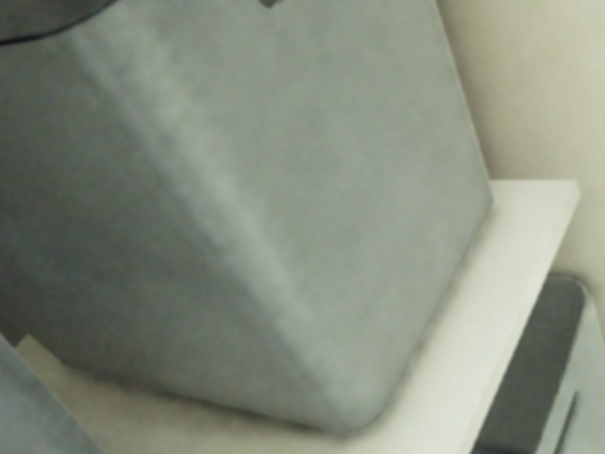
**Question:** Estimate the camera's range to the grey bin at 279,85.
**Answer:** Its depth is about 15.2 inches.

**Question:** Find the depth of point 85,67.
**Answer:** 12.7 inches, roughly.

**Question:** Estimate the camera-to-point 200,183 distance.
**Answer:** About 14.2 inches.

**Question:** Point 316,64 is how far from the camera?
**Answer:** It's roughly 16.0 inches from the lens.

